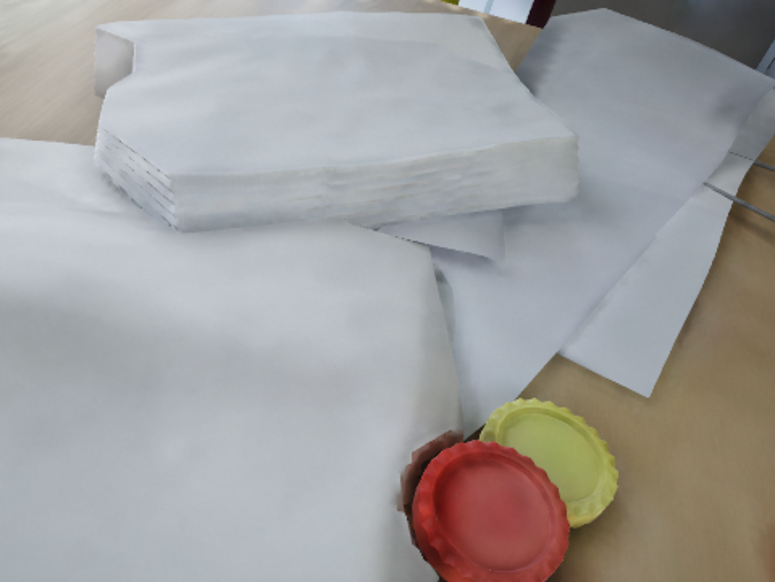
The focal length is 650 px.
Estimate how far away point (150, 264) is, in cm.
16.3
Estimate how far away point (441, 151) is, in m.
0.210
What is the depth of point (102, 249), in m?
0.162
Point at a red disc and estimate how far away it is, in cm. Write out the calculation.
Position in the image: (515, 500)
Opposite edges: (412, 510), (566, 510)
Size in the image = 566 − 412 = 154 px
Actual size ≈ 3.3 cm
Depth = focal length × actual size ÷ size in the image = 650 × 3.3 ÷ 154 = 13.9 cm
